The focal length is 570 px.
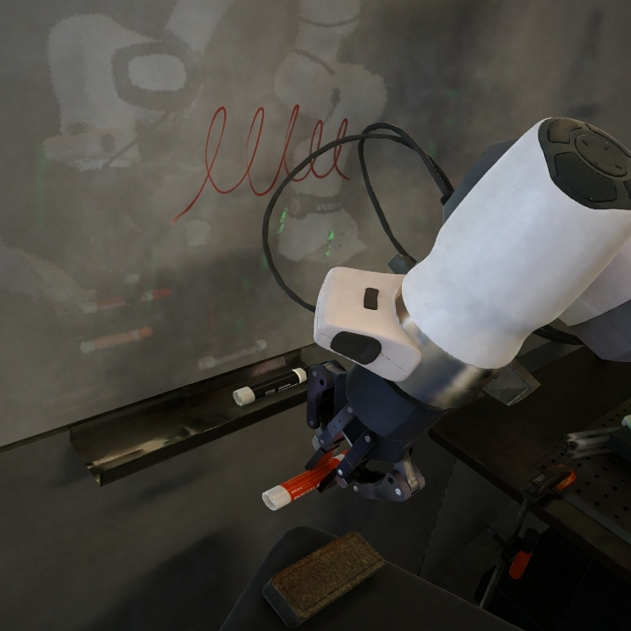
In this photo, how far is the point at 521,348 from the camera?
4.198 feet

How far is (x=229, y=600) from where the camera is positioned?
89.7 centimetres

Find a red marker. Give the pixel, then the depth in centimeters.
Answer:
[271,497], 47.9 centimeters

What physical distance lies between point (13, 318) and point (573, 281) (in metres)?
0.423

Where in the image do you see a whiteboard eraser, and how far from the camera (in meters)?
[337, 577], 0.587 meters

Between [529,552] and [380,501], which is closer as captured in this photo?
[529,552]

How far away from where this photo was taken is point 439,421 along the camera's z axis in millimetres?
846

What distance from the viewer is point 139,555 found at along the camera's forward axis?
70.5 cm

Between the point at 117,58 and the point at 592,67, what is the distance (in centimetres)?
82.4

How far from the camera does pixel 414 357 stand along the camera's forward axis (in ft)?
1.150

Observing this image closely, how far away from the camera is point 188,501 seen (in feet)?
2.374

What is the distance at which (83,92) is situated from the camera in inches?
17.00

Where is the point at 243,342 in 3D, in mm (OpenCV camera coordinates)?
(-84, 32, 667)

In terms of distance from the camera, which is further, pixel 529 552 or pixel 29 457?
pixel 529 552

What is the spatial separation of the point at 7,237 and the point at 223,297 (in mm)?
227

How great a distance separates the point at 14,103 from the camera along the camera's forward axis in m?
0.405

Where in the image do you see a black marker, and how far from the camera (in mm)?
[301,376], 690 mm

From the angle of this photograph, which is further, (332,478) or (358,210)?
(358,210)

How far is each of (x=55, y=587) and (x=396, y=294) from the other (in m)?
0.534

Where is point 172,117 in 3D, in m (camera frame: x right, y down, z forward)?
(-0.123, -0.170, 0.488)
